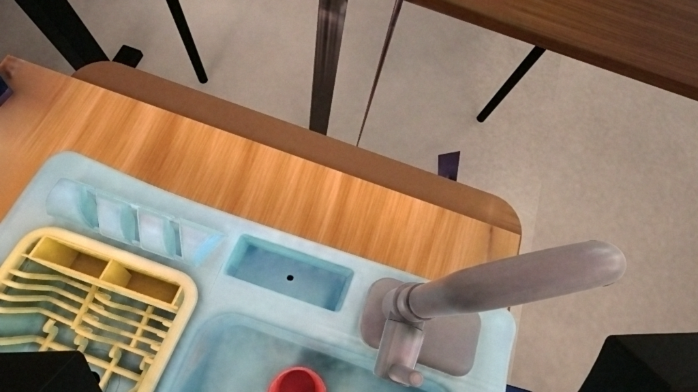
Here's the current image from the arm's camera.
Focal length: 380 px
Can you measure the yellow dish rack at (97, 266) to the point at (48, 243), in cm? 4.2 cm
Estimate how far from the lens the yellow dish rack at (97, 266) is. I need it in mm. 312 mm
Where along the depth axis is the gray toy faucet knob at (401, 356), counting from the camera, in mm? 236 mm
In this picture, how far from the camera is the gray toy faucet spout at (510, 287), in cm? 15.0 cm
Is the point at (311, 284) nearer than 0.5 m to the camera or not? yep
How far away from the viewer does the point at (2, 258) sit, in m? 0.274 m
